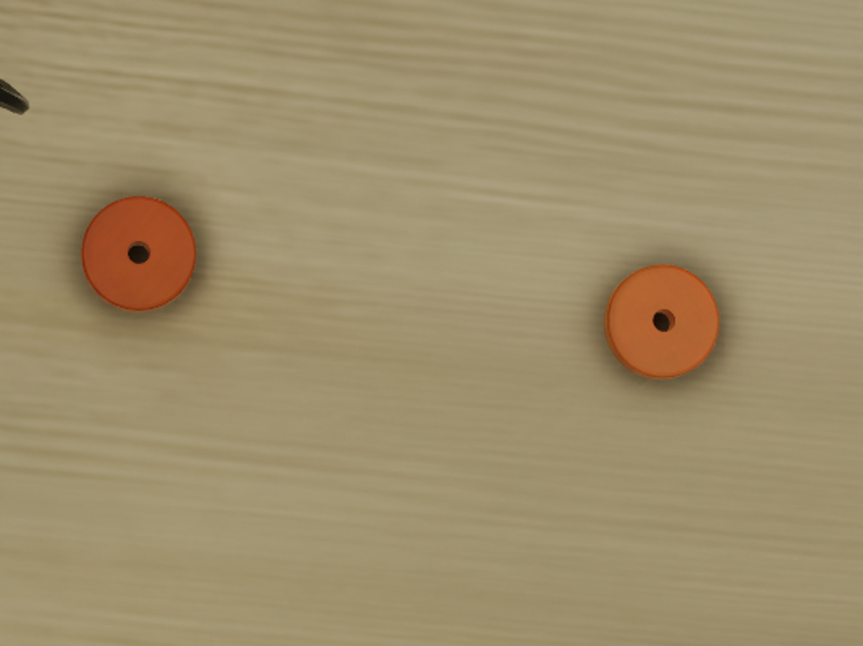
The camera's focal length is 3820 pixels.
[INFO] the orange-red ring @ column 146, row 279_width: 0.04 metres
